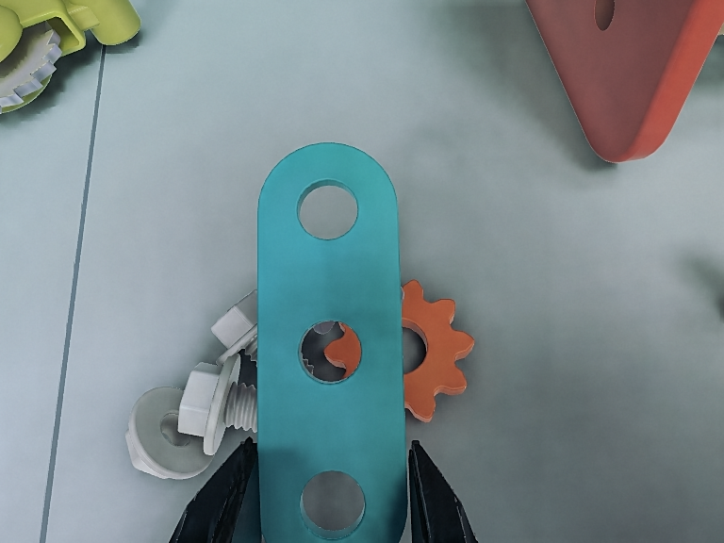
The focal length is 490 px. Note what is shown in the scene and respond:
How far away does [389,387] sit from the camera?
11.6 cm

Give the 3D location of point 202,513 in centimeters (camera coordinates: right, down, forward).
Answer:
(-3.1, 4.8, 9.6)

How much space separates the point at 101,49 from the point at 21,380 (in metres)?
0.194

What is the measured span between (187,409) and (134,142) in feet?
0.511

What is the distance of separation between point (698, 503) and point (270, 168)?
0.690ft

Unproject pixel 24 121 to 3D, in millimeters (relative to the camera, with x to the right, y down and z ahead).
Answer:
(-181, -81, 262)

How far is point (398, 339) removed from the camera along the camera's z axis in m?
0.118

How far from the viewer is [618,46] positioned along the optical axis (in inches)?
7.34

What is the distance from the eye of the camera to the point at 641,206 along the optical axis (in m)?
0.207

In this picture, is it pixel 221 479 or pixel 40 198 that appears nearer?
pixel 221 479

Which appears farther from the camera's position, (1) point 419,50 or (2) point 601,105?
(1) point 419,50

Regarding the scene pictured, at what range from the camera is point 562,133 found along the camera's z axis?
8.98 inches

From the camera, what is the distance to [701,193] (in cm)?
20.8

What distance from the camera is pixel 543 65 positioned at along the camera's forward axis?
248mm

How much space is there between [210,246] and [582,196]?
0.164m

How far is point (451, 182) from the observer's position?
0.725ft

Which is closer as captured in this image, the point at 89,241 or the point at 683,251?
the point at 683,251
